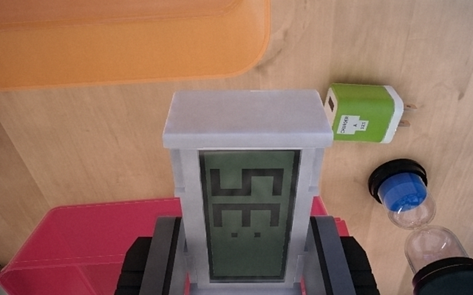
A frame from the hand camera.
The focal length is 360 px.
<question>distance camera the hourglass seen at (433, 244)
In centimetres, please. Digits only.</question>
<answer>22.9</answer>
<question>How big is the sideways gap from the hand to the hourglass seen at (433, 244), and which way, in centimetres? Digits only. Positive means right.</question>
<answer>12.2</answer>
